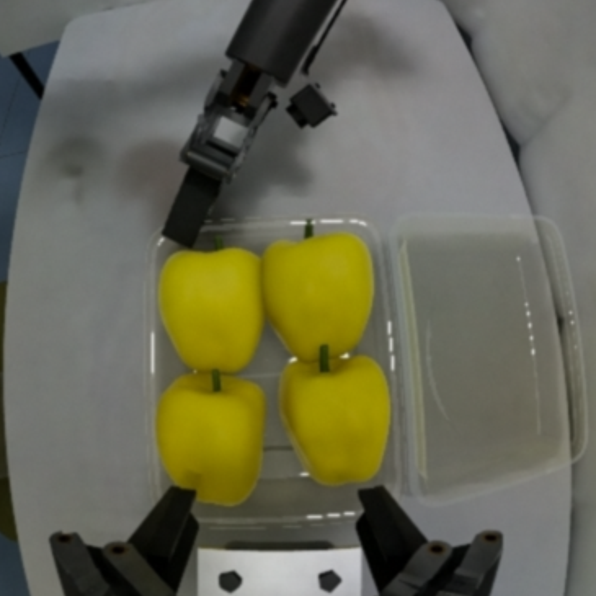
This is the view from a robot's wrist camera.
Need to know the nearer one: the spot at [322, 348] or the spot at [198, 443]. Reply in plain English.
The spot at [198, 443] is nearer.
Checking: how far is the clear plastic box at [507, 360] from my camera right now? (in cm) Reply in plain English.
Estimated at 30.7 centimeters.
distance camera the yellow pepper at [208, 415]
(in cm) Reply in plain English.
It's 21.7 centimeters away.
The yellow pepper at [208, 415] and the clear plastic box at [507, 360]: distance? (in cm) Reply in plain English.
Around 24.4 centimeters, point to point.
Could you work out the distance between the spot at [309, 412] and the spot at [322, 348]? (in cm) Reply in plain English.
About 4.3 centimeters apart.
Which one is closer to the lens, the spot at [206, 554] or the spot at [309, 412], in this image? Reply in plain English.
The spot at [206, 554], it seems.
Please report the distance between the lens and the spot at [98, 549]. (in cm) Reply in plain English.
I'd say 10.5 centimeters.
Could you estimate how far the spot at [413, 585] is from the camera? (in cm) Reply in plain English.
Around 9.1 centimeters.
